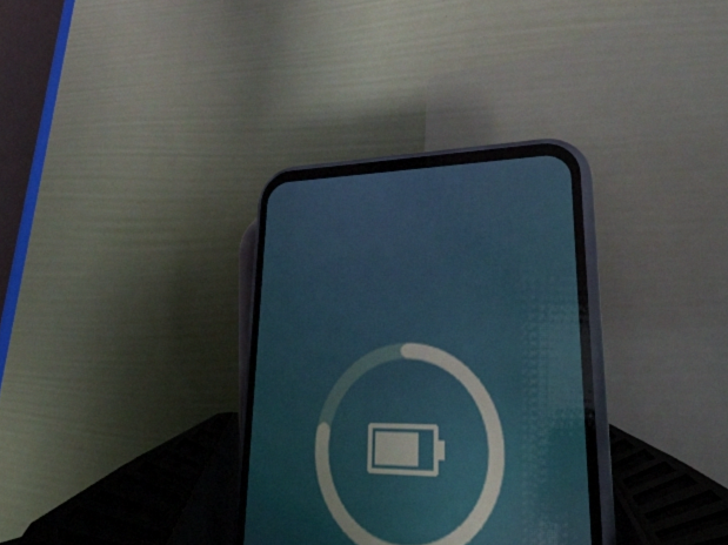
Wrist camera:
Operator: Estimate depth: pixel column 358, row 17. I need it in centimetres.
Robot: 22.6 centimetres
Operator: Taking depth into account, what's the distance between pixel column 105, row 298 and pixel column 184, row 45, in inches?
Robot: 4.1 inches
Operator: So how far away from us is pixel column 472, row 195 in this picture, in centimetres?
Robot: 12.2 centimetres
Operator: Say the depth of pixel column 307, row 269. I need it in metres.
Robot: 0.131 metres
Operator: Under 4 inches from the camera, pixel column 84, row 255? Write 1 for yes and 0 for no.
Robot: 0
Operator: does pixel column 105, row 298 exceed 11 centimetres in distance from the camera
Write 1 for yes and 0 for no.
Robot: 1
